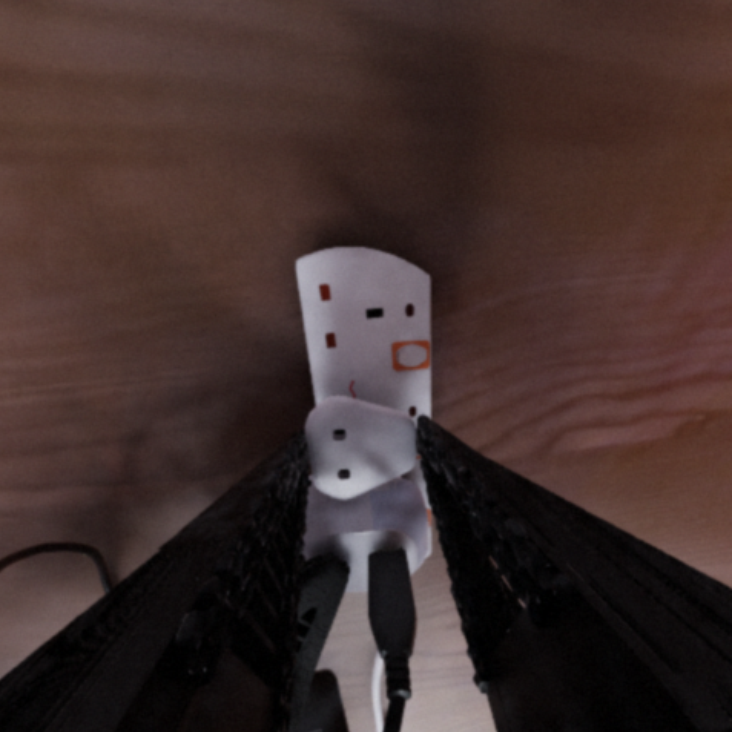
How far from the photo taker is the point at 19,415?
5.29 inches

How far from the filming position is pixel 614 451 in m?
0.175

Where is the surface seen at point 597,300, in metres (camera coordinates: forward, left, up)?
(0.142, -0.147, 0.042)

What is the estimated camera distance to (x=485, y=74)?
108 millimetres

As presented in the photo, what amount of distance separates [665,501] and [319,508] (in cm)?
29.5

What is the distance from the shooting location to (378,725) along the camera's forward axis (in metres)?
0.227

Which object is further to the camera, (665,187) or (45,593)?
(45,593)

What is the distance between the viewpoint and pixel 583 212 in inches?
5.01

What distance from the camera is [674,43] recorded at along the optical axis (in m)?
0.109

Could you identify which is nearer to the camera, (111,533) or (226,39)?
(226,39)

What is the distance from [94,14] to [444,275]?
0.186 metres

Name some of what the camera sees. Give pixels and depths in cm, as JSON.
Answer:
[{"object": "usb plug", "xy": [395, 620], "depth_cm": 7.8}, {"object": "white plug", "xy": [338, 456], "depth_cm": 9.4}, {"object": "white cord", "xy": [379, 715], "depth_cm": 22.5}]

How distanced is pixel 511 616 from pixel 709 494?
0.296m

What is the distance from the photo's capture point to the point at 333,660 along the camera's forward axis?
21.4 cm

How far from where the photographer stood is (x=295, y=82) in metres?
0.104

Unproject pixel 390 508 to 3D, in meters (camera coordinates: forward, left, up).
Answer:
(0.104, -0.012, -0.064)

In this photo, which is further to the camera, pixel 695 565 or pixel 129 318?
pixel 695 565

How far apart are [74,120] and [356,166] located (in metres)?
0.126
